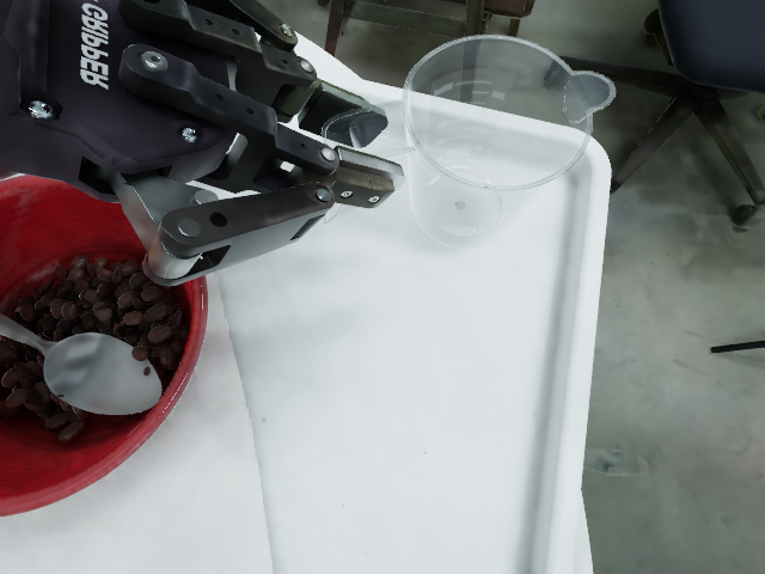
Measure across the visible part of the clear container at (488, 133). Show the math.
Real size ~ 8.2 cm
Endpoints: (417, 62), (546, 190)
Size in pixels = sqrt((546 - 417)**2 + (190 - 62)**2) = 182 px
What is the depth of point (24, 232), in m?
0.229
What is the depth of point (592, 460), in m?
0.484
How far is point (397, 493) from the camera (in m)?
0.227
